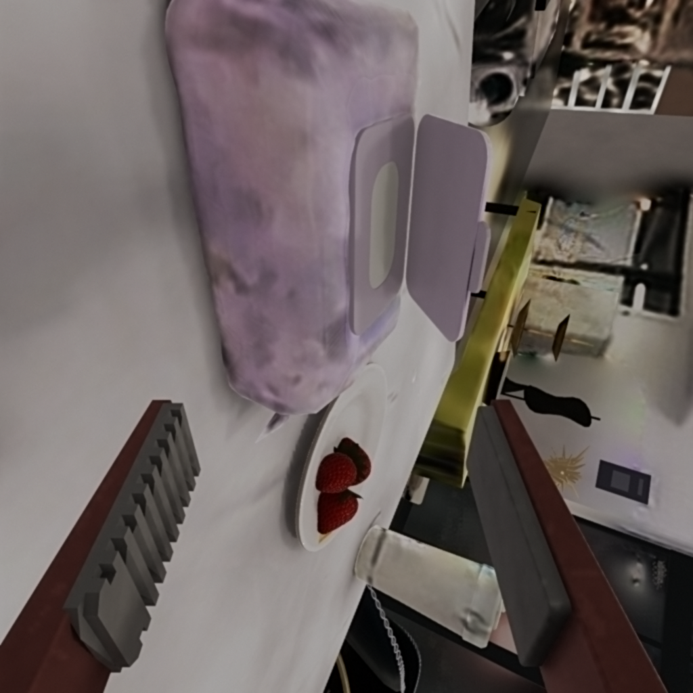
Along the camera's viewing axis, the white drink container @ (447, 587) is five hundred two millimetres out.
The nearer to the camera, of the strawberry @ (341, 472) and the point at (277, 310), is the point at (277, 310).
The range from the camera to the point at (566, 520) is seventy-one millimetres.
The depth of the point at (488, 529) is eighty-seven millimetres.
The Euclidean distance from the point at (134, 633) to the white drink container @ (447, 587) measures five hundred four millimetres.
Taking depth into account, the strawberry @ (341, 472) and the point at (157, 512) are two hundred sixty-four millimetres apart.
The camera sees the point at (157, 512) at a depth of eighty millimetres.
